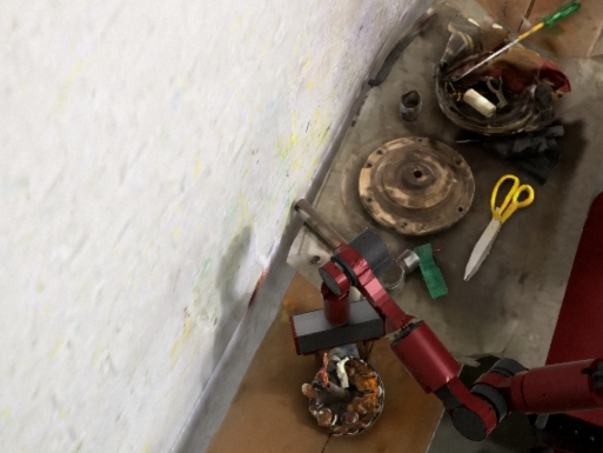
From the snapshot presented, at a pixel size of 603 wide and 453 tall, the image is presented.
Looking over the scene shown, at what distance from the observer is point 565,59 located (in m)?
2.343

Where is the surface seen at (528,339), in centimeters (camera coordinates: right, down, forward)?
(41.2, 20.5, 205.6)

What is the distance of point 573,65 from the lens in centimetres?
233.4

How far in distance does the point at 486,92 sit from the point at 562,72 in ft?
0.507

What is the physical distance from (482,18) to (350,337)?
85.3 centimetres

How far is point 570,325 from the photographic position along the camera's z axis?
2234 mm

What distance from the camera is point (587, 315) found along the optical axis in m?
2.242

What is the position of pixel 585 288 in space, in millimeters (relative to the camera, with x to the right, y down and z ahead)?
(571, 125, 2271)

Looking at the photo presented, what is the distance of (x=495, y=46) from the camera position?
231.6 cm

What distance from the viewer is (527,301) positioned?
208.3 centimetres

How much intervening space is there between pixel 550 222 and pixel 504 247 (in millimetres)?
107

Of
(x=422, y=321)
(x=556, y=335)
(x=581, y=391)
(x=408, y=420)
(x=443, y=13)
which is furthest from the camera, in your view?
(x=443, y=13)

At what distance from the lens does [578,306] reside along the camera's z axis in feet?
7.391

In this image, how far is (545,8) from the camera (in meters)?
2.416

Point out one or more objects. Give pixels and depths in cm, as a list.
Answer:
- yellow handled scissors (487, 239): 213.3 cm
- black cloth (518, 155): 222.0 cm
- copper wound stator (333, 398): 196.6 cm
- white capacitor (486, 107): 224.8 cm
- brown circular metal cover (442, 204): 214.4 cm

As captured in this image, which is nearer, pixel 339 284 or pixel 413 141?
pixel 339 284

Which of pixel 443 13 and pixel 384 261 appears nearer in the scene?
pixel 384 261

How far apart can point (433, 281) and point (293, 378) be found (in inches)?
12.50
